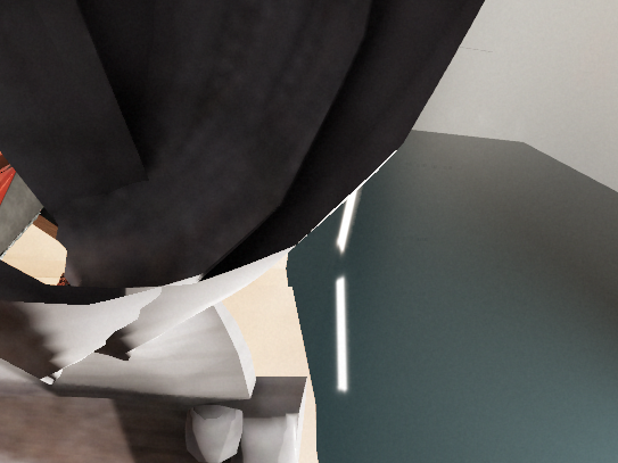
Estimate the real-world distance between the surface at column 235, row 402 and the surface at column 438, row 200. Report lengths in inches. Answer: 72.5 in
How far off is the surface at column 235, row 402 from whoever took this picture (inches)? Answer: 2.7 in
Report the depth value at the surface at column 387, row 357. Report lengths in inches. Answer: 36.5 in
